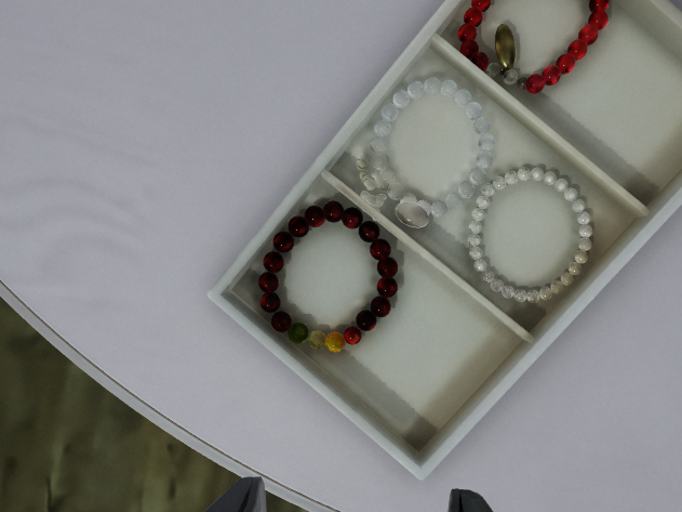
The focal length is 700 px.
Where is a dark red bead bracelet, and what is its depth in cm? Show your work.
Pixel: (368, 318)
Edges: (273, 328), (380, 229)
Apparent size = √((380 − 273)² + (328 − 229)²) = 146 px
True size ≈ 7.0 cm
Distance = focal length × true size ÷ apparent size = 700 × 7.0 ÷ 146 = 33.6 cm
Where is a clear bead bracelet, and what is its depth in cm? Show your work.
Pixel: (414, 212)
Edges: (382, 107), (473, 192)
Apparent size = √((473 − 382)² + (192 − 107)²) = 125 px
True size ≈ 5.8 cm
Distance = focal length × true size ÷ apparent size = 700 × 5.8 ÷ 125 = 32.5 cm
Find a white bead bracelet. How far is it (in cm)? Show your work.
Pixel: (498, 185)
Edges: (524, 300), (535, 167)
Apparent size = √((535 − 524)² + (300 − 167)²) = 133 px
True size ≈ 6.2 cm
Distance = focal length × true size ÷ apparent size = 700 × 6.2 ÷ 133 = 32.6 cm
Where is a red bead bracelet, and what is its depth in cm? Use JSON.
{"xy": [599, 23], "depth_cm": 31.0}
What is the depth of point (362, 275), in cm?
34.3
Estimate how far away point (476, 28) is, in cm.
31.7
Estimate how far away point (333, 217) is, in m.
0.33
